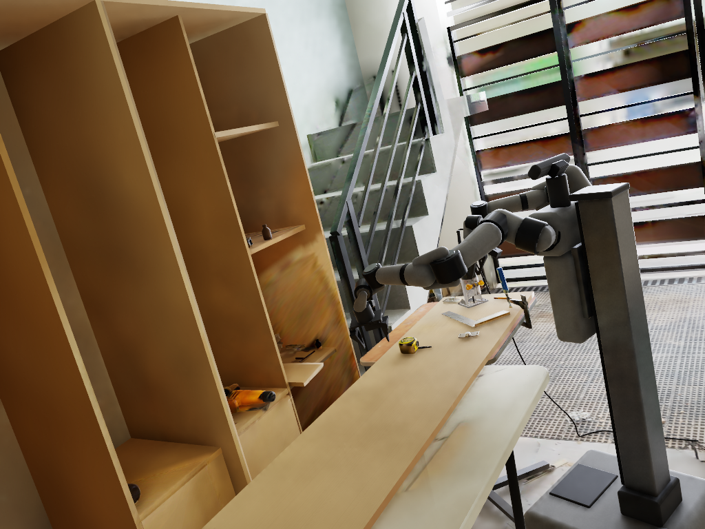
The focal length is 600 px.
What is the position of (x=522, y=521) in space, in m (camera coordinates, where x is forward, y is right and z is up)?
(1.778, 0.507, -0.764)

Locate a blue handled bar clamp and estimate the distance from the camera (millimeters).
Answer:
[504,286], 2258 millimeters

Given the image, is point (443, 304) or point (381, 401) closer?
point (381, 401)

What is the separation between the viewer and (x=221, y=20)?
224.1cm

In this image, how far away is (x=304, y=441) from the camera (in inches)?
64.92

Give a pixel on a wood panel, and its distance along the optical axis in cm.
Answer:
(296, 378), 233.6 cm

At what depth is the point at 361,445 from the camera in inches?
60.98

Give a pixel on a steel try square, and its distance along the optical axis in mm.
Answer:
(489, 317), 2192 mm

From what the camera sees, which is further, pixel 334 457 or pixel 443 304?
pixel 443 304

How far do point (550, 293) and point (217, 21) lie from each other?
1.56m

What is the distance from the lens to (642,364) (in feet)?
5.67

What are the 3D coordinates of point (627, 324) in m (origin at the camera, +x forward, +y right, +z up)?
(1.685, 0.776, -0.168)

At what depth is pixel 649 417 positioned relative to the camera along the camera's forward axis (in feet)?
5.77

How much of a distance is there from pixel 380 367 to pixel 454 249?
23.19 inches

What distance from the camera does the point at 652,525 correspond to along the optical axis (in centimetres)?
180.6

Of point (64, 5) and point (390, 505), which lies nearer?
point (390, 505)

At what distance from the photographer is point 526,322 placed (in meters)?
2.21

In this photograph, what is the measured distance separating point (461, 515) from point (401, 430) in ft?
1.22

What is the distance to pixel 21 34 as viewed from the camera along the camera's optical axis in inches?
71.05

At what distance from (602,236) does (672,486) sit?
829 mm
